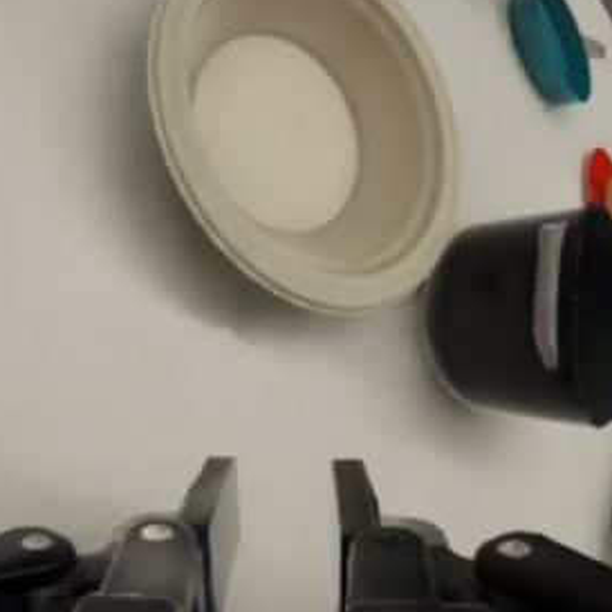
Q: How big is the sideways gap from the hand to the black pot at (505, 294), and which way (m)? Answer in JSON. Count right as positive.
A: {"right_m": 0.094}
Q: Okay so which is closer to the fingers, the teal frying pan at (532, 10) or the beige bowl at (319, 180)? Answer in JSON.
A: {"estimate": "beige bowl"}
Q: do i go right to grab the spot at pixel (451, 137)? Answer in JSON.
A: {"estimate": true}
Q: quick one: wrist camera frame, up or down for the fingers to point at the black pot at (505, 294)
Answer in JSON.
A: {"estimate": "up"}
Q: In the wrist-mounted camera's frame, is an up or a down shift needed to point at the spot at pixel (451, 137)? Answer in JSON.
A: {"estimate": "up"}
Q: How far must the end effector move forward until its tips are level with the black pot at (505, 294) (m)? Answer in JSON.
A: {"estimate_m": 0.121}
